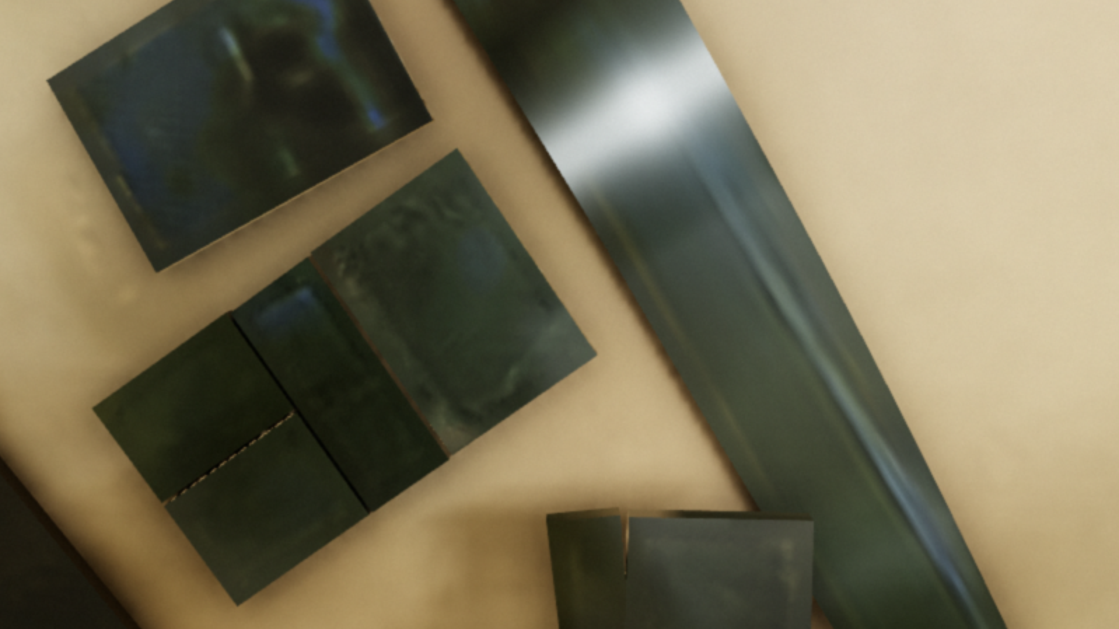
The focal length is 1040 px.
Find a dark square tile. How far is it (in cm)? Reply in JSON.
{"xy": [458, 369], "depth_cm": 12.0}
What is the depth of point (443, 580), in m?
0.126
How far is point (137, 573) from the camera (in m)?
0.127
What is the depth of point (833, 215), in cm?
12.0
